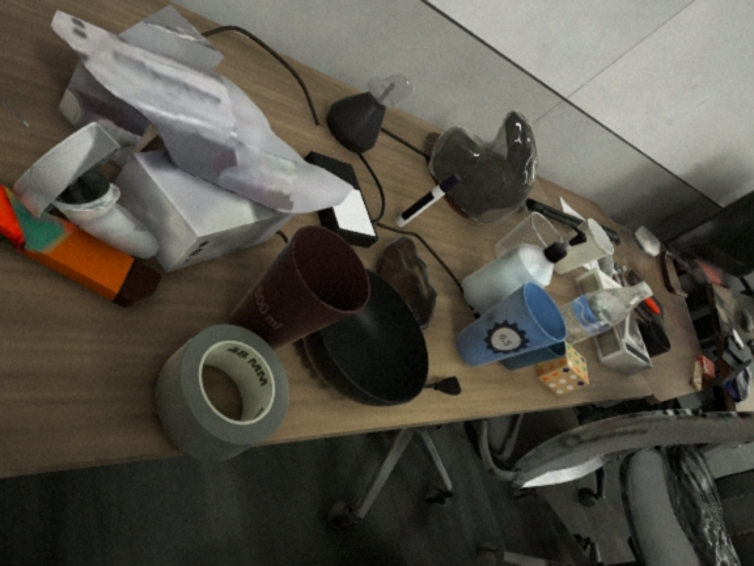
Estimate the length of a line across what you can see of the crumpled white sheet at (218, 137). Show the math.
Physical span ≈ 28.5 cm
Edge pixels: (84, 21), (306, 213)
Apparent span = √((306 − 84)² + (213 − 21)²) = 294 px
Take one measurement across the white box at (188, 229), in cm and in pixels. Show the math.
Physical span ≈ 9.6 cm
Edge pixels: (167, 272), (211, 184)
Apparent span = √((211 − 167)² + (272 − 184)²) = 98 px
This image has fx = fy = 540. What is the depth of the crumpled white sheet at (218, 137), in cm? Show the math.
Distance = focal length × physical span / apparent span = 540 × 28.5 / 294 = 52.3 cm
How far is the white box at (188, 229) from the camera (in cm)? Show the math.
Distance = focal length × physical span / apparent span = 540 × 9.6 / 98 = 52.9 cm
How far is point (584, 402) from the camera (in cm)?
96.7
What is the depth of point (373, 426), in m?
0.611
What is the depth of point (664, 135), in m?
1.468
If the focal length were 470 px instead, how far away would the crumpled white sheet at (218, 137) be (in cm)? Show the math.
Distance = focal length × physical span / apparent span = 470 × 28.5 / 294 = 45.6 cm
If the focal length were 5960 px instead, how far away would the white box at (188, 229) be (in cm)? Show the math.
Distance = focal length × physical span / apparent span = 5960 × 9.6 / 98 = 583.8 cm
